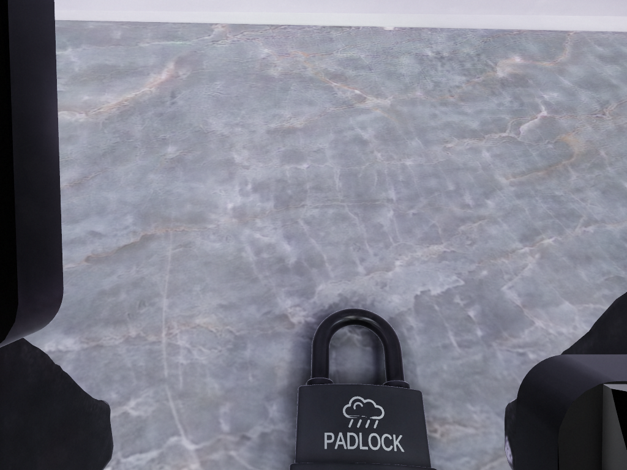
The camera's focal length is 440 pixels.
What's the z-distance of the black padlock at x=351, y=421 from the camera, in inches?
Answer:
6.8 inches
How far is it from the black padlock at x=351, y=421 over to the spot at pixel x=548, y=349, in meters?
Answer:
0.116 meters
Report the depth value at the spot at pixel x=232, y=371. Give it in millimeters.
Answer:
208 millimeters
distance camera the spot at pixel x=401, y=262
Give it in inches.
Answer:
9.7 inches
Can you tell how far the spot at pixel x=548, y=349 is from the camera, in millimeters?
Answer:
221 millimeters
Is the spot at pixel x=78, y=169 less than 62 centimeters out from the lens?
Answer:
yes
